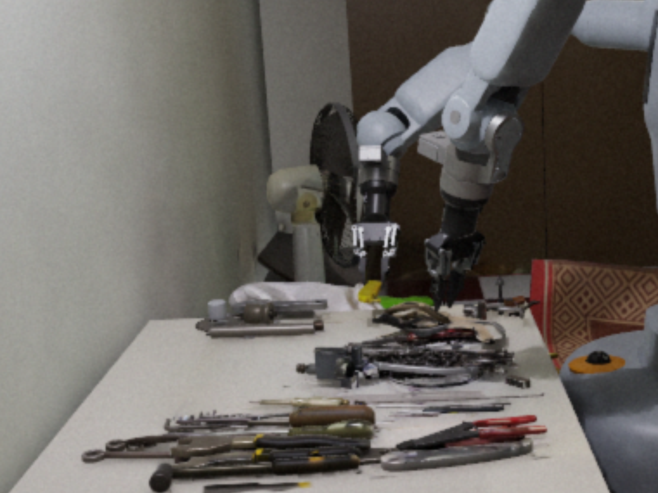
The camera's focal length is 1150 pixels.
- How much distance separates the camera from the spot at (503, 115)?
Options: 1.5 m | 0.7 m
- 1.5 m
- What's the distance to the grey metal tube located at (303, 327) from the camera position?
Options: 2.0 m | 3.4 m
- 2.0 m
- For this image, determine the depth of the spot at (40, 104).
Options: 1.0 m | 1.7 m
- 1.7 m
- How far back from the lens is the spot at (0, 486)?
Options: 6.1 m | 1.4 m | 3.8 m | 2.3 m
- 1.4 m
- Camera-to-spot at (374, 184) range?
Options: 1.1 m | 2.1 m
- 2.1 m
